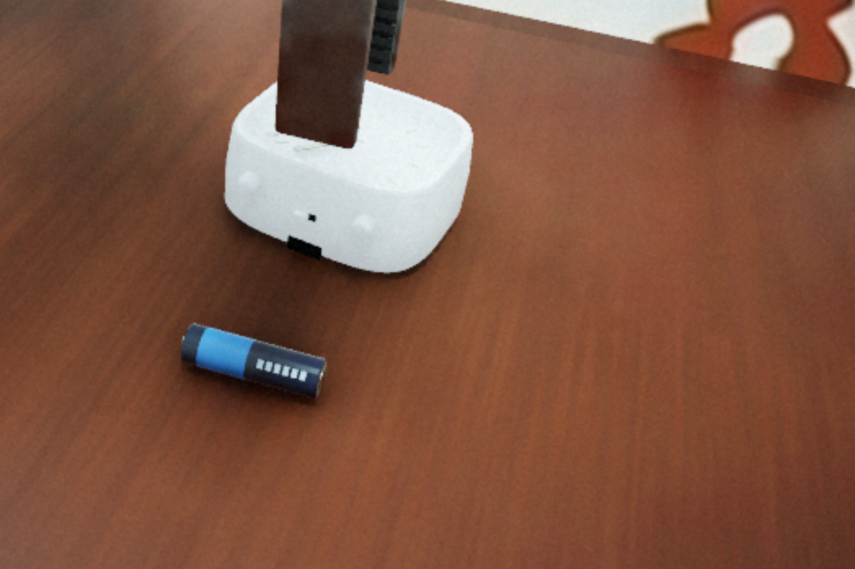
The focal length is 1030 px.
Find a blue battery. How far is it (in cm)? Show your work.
Pixel: (212, 354)
Endpoints: (181, 340), (324, 380)
Apparent span = sqrt((324 - 181)^2 + (380 - 340)^2) = 148 px
True span: about 5.0 cm
Distance from the camera = focal length * true span / apparent span = 1030 * 5.0 / 148 = 34.8 cm
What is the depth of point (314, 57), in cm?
25.2
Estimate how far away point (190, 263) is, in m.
0.402
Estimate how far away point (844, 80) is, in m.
0.604
